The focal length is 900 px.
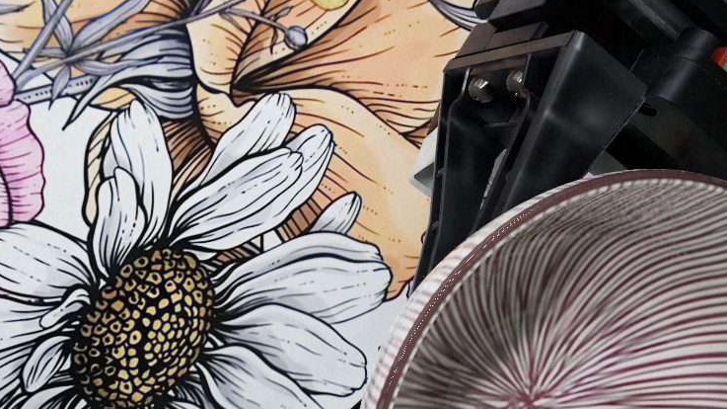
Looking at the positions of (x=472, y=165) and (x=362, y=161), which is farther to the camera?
(x=362, y=161)

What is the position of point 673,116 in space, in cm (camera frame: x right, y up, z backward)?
(7.0, 2.0, -20.3)

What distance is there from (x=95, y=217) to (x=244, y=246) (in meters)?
0.094

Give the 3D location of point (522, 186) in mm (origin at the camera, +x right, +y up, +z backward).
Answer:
(35, 4, -199)

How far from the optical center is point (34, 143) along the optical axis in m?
0.512

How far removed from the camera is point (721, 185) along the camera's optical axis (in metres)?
0.168

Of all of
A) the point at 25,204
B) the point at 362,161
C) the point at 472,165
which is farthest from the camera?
the point at 362,161

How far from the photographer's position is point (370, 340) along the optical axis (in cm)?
61.7

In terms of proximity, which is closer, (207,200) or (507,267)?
(507,267)

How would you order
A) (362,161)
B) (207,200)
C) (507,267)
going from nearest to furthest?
(507,267), (207,200), (362,161)

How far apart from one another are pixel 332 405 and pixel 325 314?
0.207 ft

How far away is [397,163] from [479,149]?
37.4cm

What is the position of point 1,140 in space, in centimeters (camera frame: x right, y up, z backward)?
(-20.3, 3.6, -50.4)

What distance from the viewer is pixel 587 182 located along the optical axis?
0.521 feet

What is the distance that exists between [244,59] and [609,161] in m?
0.349

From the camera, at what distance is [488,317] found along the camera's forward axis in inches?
8.04

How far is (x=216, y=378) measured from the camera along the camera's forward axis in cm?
57.1

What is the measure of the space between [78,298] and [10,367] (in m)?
0.053

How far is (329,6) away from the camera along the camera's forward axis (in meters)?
0.583

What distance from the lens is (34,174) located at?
51.3cm

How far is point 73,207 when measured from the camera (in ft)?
1.719

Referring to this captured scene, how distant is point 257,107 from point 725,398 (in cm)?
40.2

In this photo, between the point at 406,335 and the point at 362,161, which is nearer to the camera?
the point at 406,335
